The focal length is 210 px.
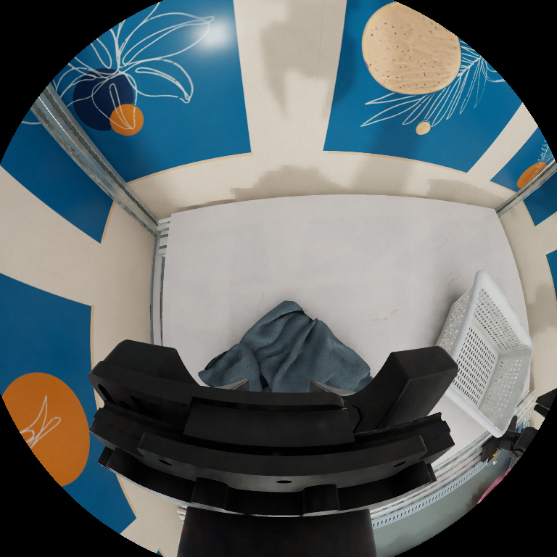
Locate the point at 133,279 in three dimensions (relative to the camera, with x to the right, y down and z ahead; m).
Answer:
(-0.313, 0.002, 0.371)

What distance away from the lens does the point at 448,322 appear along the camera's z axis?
33.1 centimetres

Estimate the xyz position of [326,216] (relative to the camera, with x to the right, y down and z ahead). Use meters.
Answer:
(0.103, -0.132, 0.421)

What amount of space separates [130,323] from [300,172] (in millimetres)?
464

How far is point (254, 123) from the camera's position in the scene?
0.853 feet

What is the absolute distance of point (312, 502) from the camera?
2.0 centimetres

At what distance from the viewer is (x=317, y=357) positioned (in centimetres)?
28.8

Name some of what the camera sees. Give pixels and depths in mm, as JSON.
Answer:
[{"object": "white plastic basket", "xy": [458, 328], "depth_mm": 277}]

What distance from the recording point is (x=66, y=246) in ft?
0.628

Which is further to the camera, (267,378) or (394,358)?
(267,378)

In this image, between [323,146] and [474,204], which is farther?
[474,204]

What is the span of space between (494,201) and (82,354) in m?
1.185

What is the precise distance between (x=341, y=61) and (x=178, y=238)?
1.449ft

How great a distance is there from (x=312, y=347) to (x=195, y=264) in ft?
0.890

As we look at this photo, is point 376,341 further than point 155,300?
No

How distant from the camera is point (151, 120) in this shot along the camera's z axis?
20.9 centimetres

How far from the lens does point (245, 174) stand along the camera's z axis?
0.372 meters

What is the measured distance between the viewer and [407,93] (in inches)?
7.31
